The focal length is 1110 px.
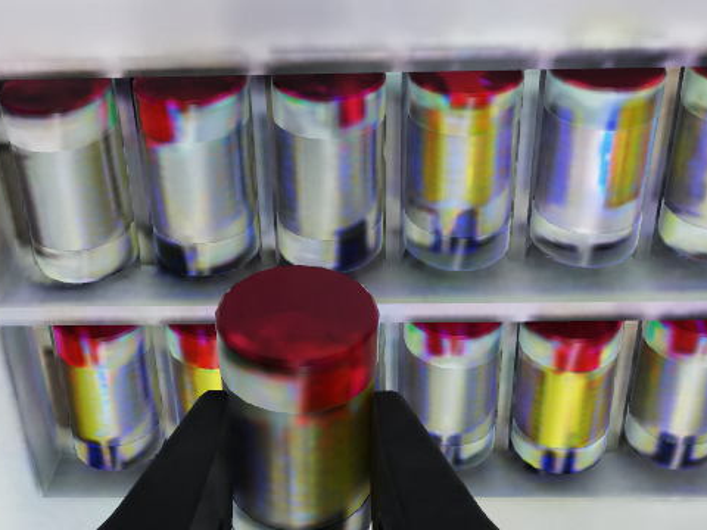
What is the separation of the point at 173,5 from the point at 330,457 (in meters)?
0.07

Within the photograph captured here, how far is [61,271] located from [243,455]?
76 mm

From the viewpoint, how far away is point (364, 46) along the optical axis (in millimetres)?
166

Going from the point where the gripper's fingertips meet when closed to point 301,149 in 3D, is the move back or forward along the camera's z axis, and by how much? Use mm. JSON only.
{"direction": "forward", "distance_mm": 45}

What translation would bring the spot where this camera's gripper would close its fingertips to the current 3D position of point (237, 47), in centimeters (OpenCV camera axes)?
(-1.1, -5.3, 3.2)

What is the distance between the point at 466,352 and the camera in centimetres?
20.2

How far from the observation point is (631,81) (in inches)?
6.87

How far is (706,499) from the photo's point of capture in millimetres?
220

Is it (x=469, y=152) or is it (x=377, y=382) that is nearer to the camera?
(x=469, y=152)

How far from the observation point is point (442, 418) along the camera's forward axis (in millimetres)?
212

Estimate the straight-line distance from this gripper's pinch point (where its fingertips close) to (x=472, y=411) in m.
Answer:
0.08

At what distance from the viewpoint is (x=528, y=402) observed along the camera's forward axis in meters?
0.21

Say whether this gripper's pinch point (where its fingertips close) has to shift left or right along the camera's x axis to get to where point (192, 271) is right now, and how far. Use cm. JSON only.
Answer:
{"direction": "left", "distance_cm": 2.2}

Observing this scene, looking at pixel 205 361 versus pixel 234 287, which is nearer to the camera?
pixel 234 287

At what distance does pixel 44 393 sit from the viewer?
0.22 meters

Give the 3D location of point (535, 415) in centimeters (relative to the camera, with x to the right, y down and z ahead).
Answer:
(3.5, 2.9, 21.4)

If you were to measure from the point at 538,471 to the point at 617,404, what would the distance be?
2.1 centimetres

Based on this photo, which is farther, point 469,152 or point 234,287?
point 469,152

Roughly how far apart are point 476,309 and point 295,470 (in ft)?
0.24

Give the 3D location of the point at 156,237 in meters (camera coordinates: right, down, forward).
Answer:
(-0.035, -0.005, 0.194)

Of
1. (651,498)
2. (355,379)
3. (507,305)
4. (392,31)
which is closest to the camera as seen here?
(355,379)

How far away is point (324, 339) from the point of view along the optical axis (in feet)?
0.40

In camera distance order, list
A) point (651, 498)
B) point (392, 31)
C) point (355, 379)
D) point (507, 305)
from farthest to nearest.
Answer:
point (651, 498) → point (507, 305) → point (392, 31) → point (355, 379)

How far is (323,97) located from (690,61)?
5.6cm

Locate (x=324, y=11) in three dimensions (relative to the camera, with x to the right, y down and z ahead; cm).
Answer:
(-0.4, -3.7, 16.3)

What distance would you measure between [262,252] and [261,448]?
3.06 inches

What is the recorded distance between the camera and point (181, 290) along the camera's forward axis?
0.20 metres
